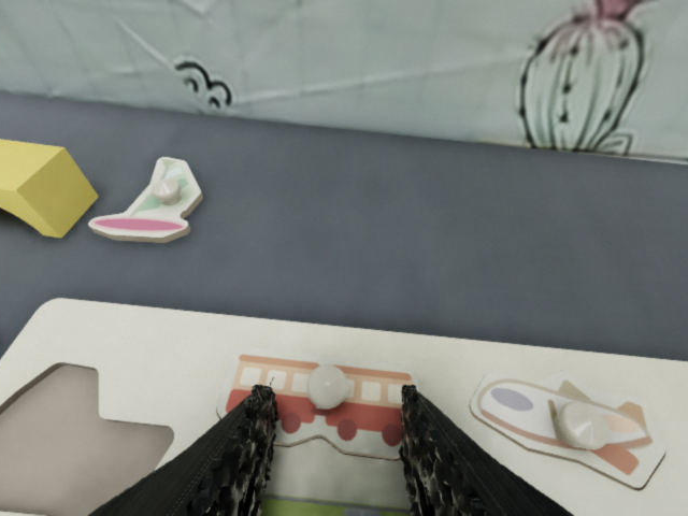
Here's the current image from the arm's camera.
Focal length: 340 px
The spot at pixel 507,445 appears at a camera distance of 9.9 centimeters.
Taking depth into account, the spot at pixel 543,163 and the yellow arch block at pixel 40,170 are 24.6 centimeters apart.
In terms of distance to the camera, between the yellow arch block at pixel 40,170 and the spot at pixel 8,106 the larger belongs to the spot at pixel 8,106.
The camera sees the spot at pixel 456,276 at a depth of 14.4 centimeters.
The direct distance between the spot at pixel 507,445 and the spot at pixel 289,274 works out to 9.4 centimeters.
